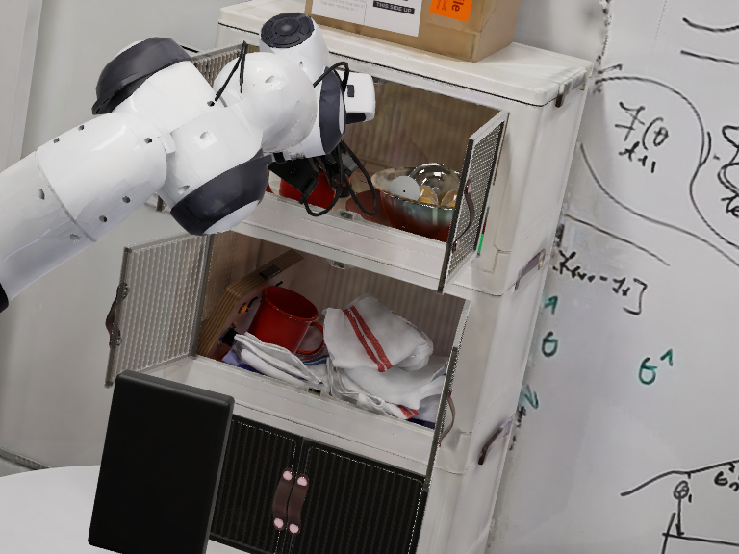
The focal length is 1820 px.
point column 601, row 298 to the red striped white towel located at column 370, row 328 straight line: 1.2 ft.
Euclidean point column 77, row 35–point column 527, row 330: 3.1 ft.
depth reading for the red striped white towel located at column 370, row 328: 8.8 ft.
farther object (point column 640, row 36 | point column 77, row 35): Point column 77, row 35.
